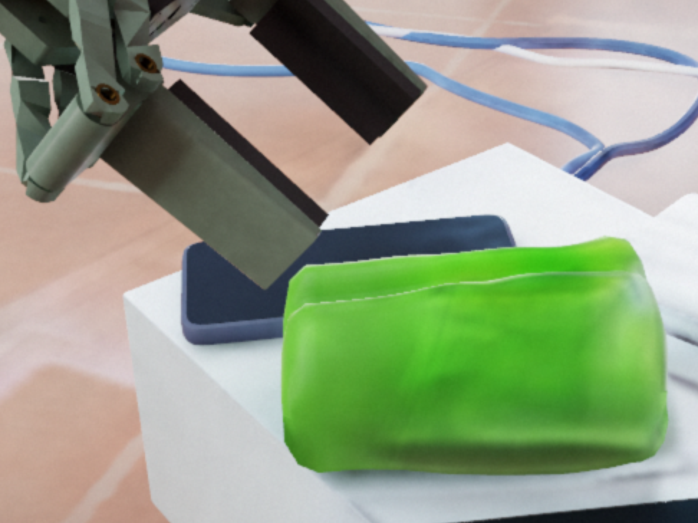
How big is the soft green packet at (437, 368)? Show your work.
Physical size ≈ 13.8 cm
Edges: (281, 384), (667, 346)
Size in pixels = sqrt((667 - 281)^2 + (384 - 346)^2) = 388 px
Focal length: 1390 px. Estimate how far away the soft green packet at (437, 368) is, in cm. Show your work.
Distance = focal length * physical size / size in pixels = 1390 * 13.8 / 388 = 49.4 cm
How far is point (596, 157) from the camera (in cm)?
142.7
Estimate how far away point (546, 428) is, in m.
0.494
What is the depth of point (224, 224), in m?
0.337
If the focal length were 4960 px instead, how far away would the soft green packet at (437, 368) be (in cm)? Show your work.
Distance = focal length * physical size / size in pixels = 4960 * 13.8 / 388 = 176.4 cm
